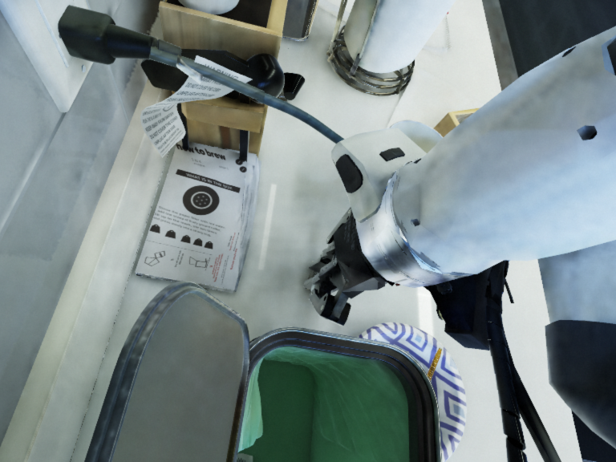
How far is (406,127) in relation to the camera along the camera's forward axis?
436 millimetres

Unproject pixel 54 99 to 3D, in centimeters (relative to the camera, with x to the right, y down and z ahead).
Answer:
(-17.0, -8.8, 19.8)

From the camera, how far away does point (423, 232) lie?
19.9 cm

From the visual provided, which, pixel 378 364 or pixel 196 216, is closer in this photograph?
pixel 378 364

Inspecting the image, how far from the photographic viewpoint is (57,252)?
236 millimetres

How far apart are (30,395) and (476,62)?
35.04 inches

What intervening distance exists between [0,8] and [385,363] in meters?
0.287

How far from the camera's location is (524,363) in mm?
470

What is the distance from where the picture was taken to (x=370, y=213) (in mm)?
233

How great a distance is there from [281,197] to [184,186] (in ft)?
0.449

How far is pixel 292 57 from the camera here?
1.910 ft

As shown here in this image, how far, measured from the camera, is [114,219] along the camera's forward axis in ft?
0.951

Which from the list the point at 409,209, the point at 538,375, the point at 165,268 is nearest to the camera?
the point at 409,209

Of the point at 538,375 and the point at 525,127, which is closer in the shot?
the point at 525,127

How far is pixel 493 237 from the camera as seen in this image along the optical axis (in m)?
0.168

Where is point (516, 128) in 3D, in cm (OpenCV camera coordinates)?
(8.7, -4.3, 14.5)

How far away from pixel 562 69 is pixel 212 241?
357 mm
